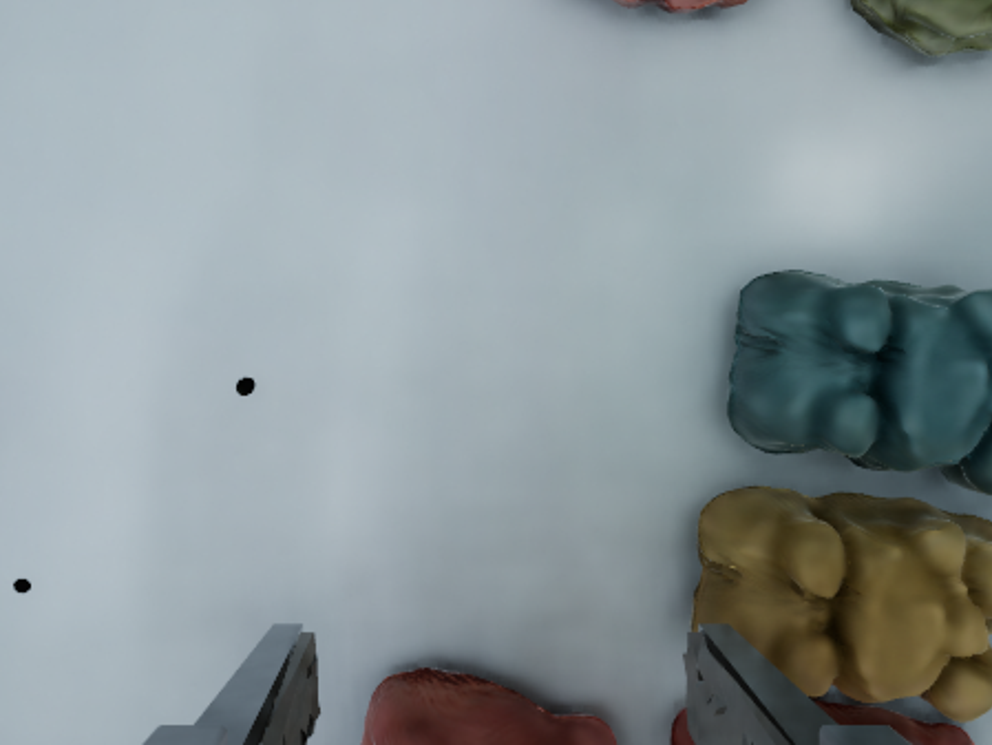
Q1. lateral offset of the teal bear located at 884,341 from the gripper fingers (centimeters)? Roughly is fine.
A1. Something like 6 centimeters to the right.

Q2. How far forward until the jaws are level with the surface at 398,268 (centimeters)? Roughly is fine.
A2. About 3 centimeters along the axis.

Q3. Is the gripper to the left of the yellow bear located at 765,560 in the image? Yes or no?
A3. Yes

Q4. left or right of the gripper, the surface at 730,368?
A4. Hmm, right.

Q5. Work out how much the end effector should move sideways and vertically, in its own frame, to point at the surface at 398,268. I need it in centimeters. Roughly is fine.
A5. The gripper should go 2 centimeters to the left and 6 centimeters up.

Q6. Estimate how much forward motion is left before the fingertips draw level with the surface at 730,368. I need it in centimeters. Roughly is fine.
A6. The surface at 730,368 is 3 centimeters ahead.

